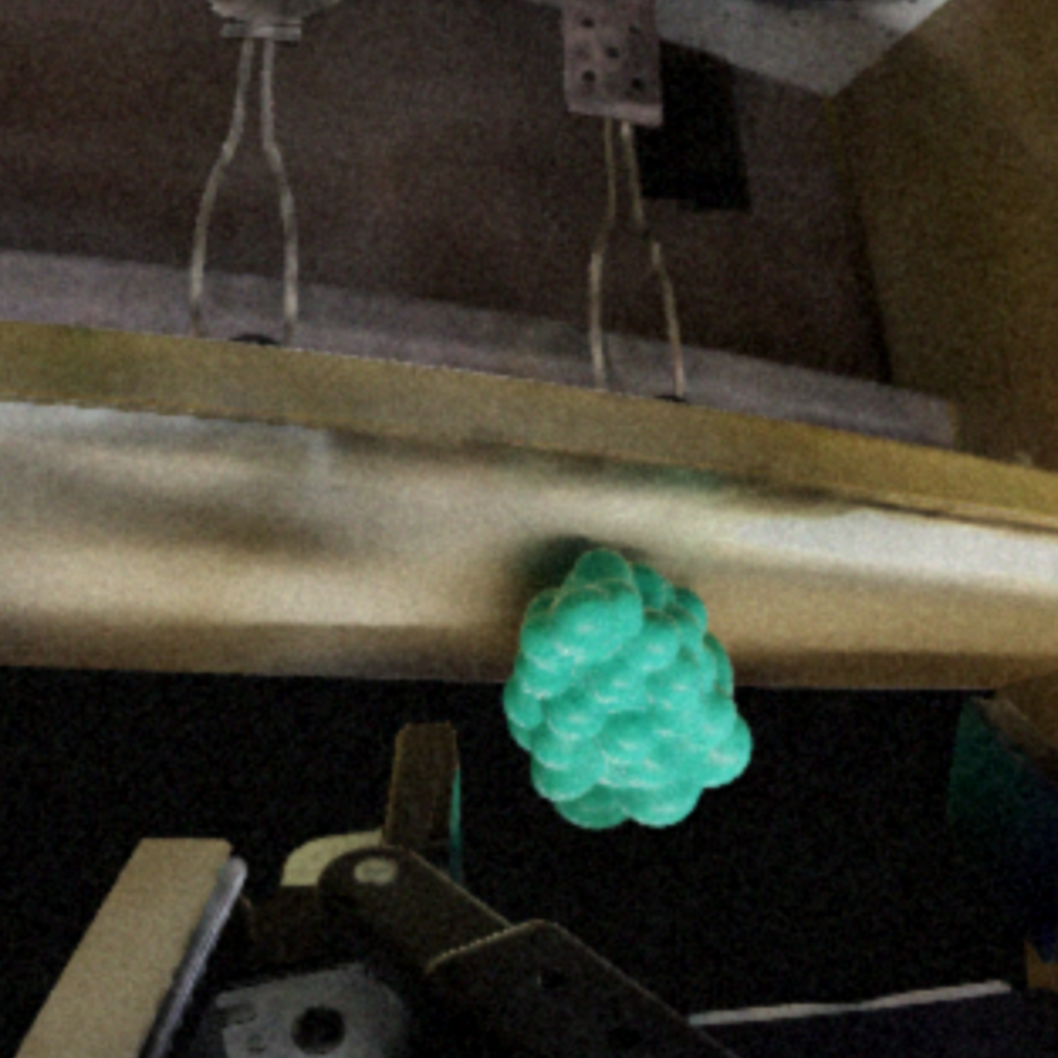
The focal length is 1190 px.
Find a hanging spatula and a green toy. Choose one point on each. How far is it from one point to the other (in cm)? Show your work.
Hanging spatula: at (613, 25), depth ~ 29.8 cm
Green toy: at (606, 721), depth ~ 18.7 cm
Gap in the image plane ~ 18.0 cm
Depth gap = 29.8 - 18.7 = 11.1 cm
Total distance = sqrt(gap in the image plane**2 + depth gap**2) = sqrt(18.0**2 + 11.1**2) = 21.1 cm
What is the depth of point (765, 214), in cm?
40.0
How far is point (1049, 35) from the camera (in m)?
0.337
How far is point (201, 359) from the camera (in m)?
0.121
